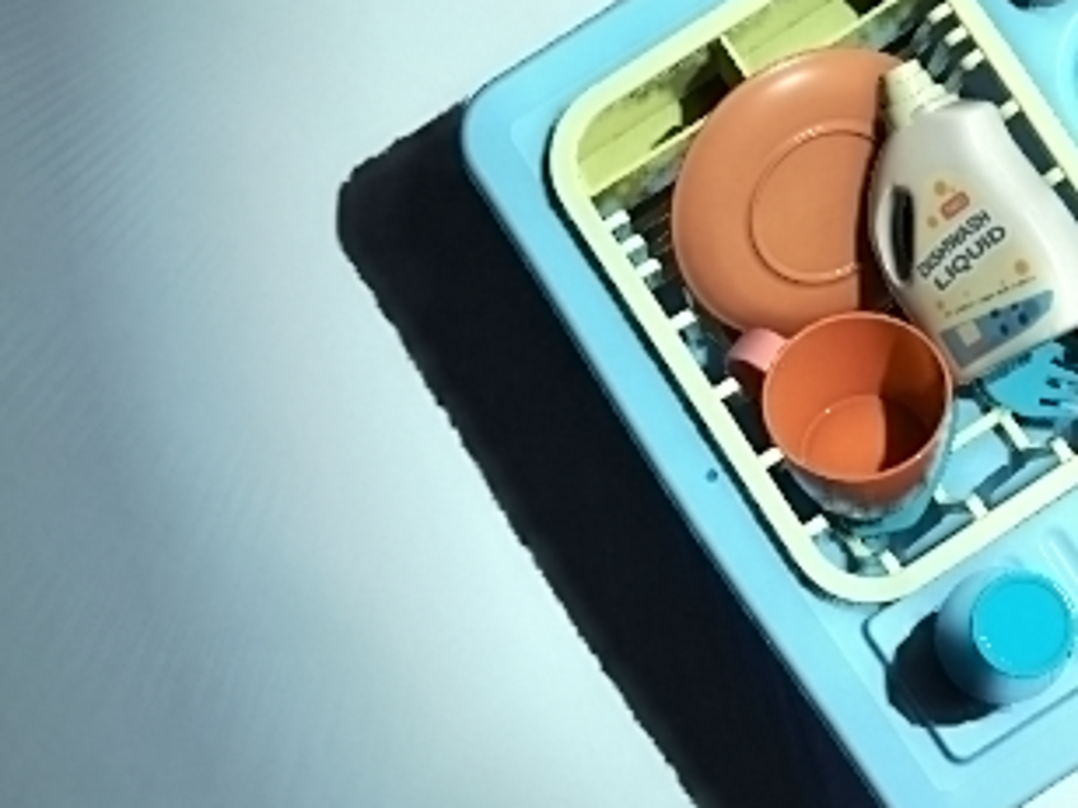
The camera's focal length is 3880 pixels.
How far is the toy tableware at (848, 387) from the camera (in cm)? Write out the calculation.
Actual span ≈ 6.2 cm
Opposite edges: (810, 325), (917, 496)
Span in the image = √((917 − 810)² + (496 − 325)²) = 202 px
Depth = focal length × actual span ÷ span in the image = 3880 × 6.2 ÷ 202 = 119.1 cm
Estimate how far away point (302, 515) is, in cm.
125.7
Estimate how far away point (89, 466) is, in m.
1.255
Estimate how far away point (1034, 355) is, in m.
1.221
